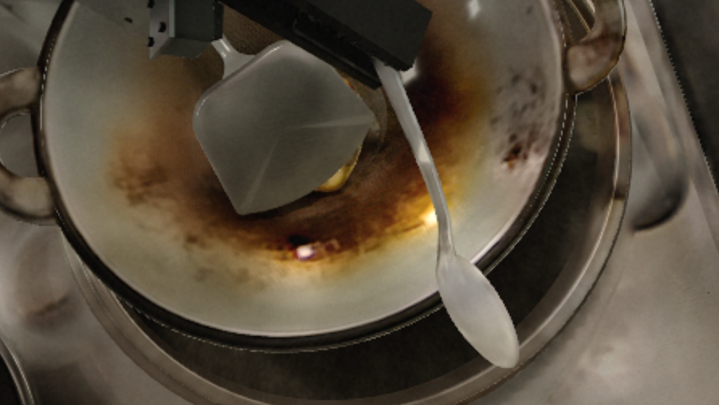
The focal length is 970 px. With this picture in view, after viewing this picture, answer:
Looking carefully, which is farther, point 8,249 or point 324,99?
point 8,249

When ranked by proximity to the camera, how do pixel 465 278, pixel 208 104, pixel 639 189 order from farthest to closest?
pixel 639 189 > pixel 208 104 > pixel 465 278

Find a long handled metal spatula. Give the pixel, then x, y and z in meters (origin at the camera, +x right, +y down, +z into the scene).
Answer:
[278,110], at (-0.053, -0.060, 0.631)

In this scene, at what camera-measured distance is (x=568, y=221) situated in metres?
0.667

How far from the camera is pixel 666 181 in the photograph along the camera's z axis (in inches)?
26.46

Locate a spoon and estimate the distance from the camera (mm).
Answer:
(455, 276), 399 mm

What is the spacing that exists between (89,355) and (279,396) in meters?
0.141

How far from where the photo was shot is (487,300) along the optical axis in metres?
0.392

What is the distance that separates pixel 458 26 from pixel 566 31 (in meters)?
0.085

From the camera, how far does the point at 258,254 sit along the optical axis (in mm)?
634

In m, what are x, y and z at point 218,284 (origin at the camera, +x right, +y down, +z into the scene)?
(-0.088, 0.052, 0.609)

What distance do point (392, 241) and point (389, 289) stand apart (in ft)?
0.148

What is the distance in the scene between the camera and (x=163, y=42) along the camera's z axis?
361mm

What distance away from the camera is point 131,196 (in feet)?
2.093

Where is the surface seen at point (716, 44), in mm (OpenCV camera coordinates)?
(240, -106, 655)

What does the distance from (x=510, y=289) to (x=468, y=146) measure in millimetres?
102

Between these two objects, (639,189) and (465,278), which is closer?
(465,278)

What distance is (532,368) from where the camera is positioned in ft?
2.122

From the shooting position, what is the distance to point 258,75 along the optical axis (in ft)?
2.036
